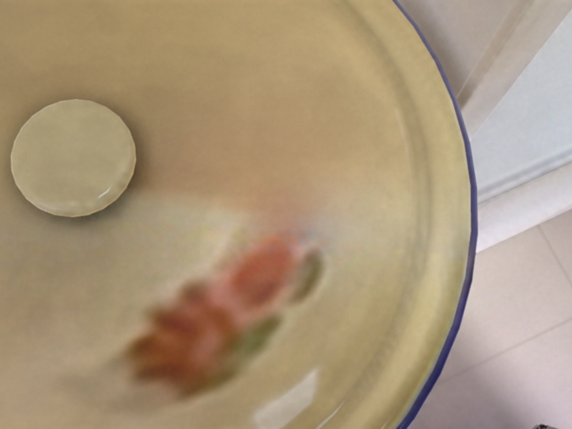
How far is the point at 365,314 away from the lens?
0.567 feet

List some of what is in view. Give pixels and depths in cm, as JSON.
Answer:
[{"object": "yellow enamel pot", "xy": [427, 387], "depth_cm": 17.4}]

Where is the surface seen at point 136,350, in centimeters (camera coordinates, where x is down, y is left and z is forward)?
(3.8, 4.2, 16.3)

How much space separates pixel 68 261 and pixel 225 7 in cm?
9.4

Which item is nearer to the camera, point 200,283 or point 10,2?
point 200,283

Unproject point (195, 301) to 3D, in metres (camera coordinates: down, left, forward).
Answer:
(0.025, 0.026, 0.165)

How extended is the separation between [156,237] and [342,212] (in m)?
0.06

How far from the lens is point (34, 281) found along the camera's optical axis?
166 mm

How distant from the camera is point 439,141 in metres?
0.19

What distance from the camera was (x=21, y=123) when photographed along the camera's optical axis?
0.18 metres

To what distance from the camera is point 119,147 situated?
0.15 m

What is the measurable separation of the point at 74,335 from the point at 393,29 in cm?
14.0

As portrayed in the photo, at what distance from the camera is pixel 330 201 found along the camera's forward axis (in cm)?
17.5

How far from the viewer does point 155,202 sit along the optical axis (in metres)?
0.17

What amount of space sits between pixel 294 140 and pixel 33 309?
89 millimetres

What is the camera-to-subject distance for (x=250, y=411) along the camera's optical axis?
16.4 cm

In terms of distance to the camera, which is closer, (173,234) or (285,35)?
(173,234)
